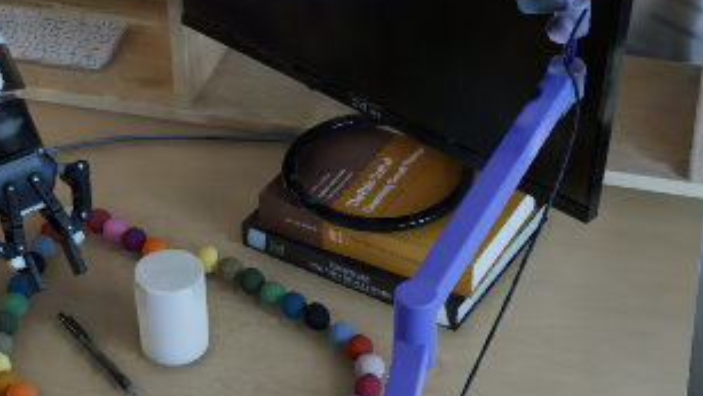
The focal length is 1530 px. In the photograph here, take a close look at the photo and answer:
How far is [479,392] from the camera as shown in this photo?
1.428 metres

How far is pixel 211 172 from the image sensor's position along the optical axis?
5.595ft

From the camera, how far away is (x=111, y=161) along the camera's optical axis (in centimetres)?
172.3

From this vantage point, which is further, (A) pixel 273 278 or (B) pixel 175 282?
(A) pixel 273 278

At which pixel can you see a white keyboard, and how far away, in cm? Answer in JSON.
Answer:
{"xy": [37, 26], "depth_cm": 190.4}

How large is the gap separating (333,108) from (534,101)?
0.684 meters

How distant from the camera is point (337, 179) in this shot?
1.571 m

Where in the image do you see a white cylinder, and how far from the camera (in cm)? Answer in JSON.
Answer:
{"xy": [168, 321], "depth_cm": 142.1}

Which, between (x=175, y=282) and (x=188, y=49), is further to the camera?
(x=188, y=49)

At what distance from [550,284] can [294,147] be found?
302 mm

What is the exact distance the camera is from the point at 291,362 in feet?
4.795

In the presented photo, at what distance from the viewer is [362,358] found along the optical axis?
142.9 centimetres

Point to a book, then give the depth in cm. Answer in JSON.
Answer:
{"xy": [342, 273], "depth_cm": 153.8}

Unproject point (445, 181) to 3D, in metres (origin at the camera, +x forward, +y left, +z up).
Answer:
(1.567, -0.097, 0.016)

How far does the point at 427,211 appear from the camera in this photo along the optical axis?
1508 millimetres

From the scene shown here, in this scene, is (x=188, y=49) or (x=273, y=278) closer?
(x=273, y=278)

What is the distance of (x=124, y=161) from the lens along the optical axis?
5.652ft

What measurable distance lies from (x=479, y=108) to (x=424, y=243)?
0.524 feet

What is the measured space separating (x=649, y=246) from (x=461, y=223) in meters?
0.636

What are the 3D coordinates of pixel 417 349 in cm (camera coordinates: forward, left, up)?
(96.4, -4.2, -9.6)
